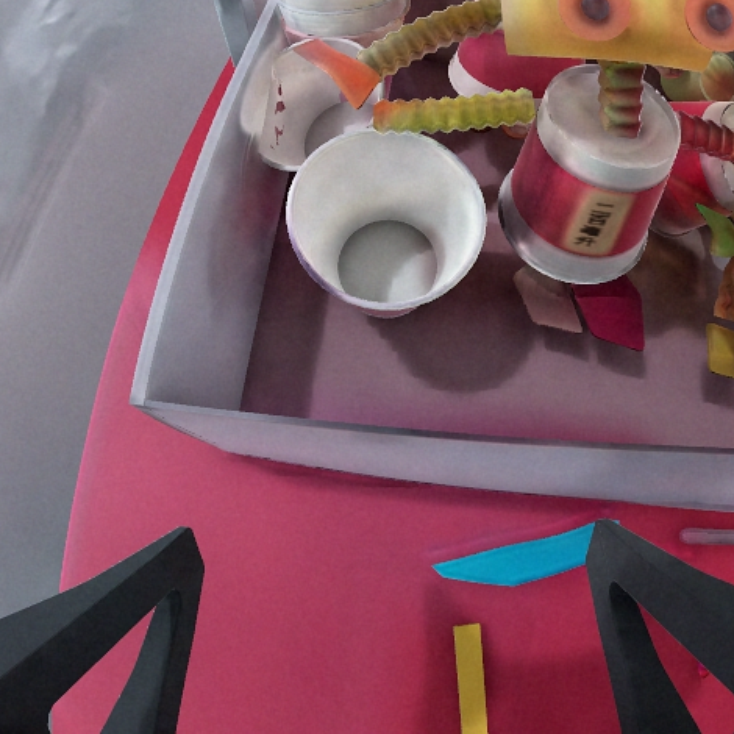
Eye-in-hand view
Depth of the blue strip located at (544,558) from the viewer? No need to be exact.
23 centimeters
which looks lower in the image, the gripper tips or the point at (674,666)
the point at (674,666)
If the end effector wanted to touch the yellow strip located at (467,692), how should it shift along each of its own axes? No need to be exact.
3 centimeters right, 15 centimeters down and 5 centimeters forward
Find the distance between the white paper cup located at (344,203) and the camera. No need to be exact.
23 centimeters
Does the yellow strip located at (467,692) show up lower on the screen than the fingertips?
yes
